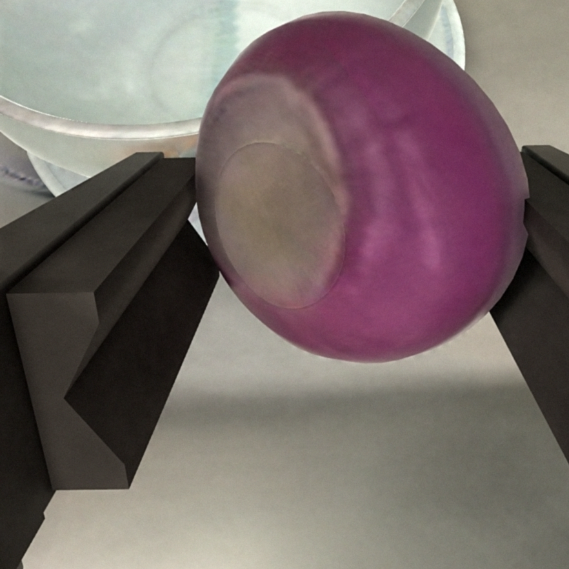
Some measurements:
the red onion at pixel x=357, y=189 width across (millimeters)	47
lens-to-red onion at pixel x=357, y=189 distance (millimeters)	76
